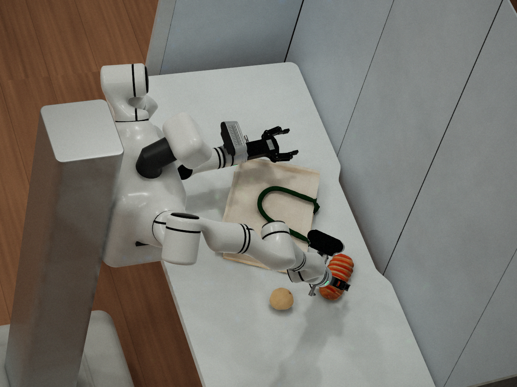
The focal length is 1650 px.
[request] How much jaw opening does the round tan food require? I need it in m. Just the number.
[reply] 0.06
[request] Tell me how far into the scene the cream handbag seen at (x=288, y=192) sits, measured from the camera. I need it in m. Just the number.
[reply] 4.50
